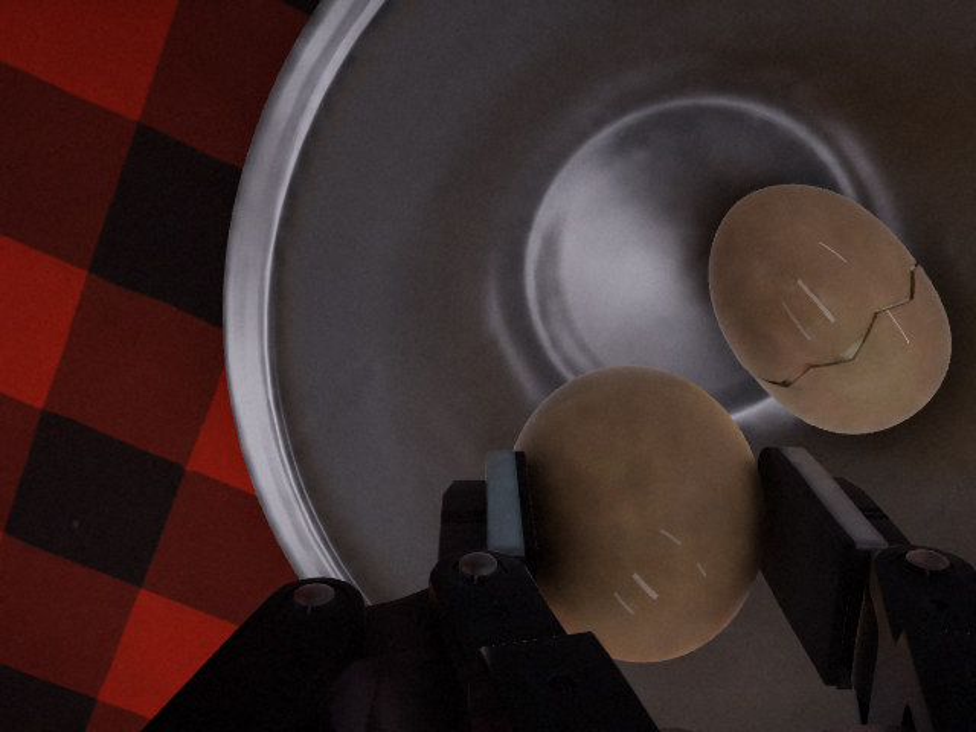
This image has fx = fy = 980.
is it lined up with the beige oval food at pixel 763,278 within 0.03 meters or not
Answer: no
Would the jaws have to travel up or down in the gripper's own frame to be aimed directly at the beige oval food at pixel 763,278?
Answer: up
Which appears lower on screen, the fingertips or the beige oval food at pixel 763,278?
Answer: the fingertips
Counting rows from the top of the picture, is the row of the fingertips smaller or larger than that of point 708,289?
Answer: larger
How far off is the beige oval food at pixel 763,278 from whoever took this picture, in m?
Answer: about 0.209 meters
